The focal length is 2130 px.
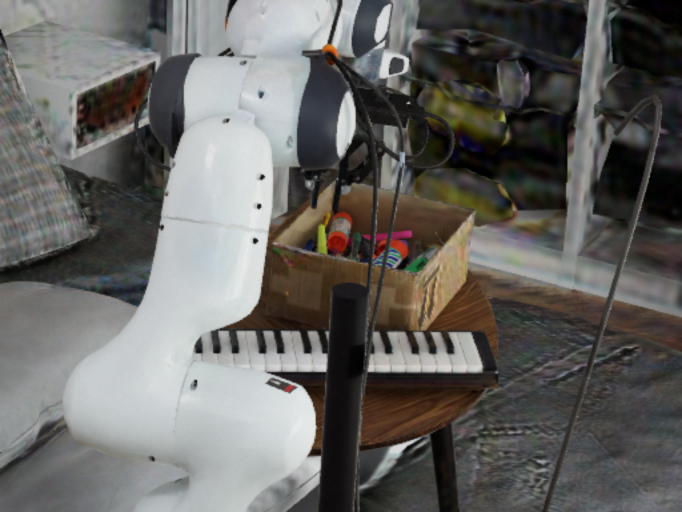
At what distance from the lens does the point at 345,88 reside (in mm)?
2193

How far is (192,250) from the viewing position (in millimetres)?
2096

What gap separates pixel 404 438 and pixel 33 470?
67.9 cm

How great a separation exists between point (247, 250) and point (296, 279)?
60.0 centimetres

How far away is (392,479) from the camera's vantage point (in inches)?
131.35

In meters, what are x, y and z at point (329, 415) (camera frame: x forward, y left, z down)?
(1.782, 0.009, 0.133)

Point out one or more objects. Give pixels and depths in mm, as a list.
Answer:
- glue stick (337, 235): 2810 mm

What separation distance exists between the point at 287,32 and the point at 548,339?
5.583ft

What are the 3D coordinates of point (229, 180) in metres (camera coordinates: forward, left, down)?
(2.097, 0.110, -0.074)

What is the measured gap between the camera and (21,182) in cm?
395.1

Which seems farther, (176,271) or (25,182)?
(25,182)

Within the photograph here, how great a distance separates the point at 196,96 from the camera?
2.181m

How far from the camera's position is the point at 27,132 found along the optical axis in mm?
4039

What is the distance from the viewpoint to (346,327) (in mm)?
1743

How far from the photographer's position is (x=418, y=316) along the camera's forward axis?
2.698 m

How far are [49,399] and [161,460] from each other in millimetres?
953

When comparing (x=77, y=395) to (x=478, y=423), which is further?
(x=478, y=423)

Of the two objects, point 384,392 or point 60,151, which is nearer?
point 384,392
